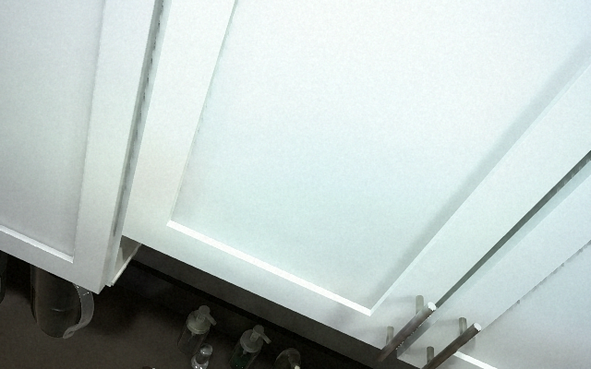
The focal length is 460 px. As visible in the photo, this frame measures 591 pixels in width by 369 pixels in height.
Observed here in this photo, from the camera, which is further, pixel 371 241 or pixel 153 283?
pixel 153 283

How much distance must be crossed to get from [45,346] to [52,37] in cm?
85.5

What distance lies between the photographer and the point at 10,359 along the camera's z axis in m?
1.02

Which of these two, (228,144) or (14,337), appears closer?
(228,144)

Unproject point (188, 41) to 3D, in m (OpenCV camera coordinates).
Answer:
(-0.105, -0.140, 0.448)

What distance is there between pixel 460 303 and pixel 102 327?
0.93 metres

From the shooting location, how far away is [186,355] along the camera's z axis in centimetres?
117.9

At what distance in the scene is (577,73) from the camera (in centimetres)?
39.7

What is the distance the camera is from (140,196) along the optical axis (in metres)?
0.58

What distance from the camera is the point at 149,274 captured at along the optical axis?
3.914 ft

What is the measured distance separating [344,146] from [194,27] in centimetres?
19.3

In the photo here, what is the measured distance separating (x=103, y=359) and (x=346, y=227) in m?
0.84

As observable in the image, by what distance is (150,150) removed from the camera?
0.54 m

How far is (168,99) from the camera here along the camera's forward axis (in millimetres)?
491

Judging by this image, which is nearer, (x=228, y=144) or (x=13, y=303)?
(x=228, y=144)

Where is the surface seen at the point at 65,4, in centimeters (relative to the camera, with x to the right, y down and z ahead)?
(-23.2, -18.2, 46.0)

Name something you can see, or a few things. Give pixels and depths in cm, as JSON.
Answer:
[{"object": "small clear container", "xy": [200, 363], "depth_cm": 114.8}, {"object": "clear soap dispenser", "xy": [250, 348], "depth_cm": 112.6}]

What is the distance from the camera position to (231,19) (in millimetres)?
433
